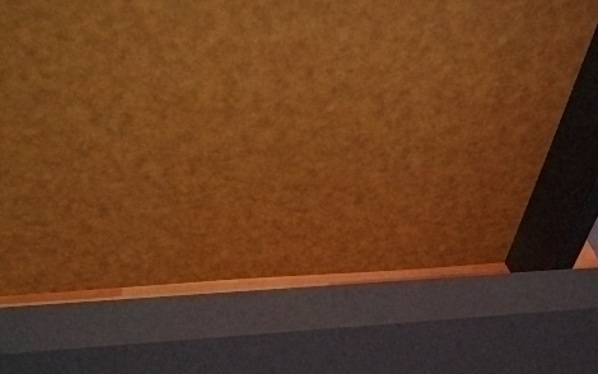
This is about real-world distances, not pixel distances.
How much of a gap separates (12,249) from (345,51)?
0.190 m

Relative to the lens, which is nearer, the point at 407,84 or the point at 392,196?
the point at 407,84

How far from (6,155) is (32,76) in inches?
1.68

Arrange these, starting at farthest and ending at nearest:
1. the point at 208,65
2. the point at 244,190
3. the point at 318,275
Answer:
the point at 318,275, the point at 244,190, the point at 208,65

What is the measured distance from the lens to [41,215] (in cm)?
32.6

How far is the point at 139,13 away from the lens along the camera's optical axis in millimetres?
272

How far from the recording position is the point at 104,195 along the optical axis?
325mm

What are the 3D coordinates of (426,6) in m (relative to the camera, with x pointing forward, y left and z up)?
(0.289, -0.054, 0.075)

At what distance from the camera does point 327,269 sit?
38.1 cm

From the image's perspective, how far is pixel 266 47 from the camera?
0.290 m

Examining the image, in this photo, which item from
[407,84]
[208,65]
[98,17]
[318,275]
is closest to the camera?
[98,17]

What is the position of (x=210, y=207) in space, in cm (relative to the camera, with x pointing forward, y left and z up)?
(34.0, 4.4, -1.1)

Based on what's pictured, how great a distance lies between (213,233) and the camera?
351mm

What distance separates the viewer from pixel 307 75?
30.1 cm

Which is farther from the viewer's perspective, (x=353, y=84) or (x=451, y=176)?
(x=451, y=176)

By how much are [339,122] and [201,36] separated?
0.250 feet

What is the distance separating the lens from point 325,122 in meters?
0.318

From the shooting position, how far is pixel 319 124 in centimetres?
31.8

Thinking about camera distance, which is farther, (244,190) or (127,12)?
(244,190)

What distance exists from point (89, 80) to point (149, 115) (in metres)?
0.029

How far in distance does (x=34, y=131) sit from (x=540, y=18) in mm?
226

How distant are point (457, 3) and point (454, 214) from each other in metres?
0.122

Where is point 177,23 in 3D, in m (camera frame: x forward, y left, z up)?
(0.277, 0.049, 0.065)
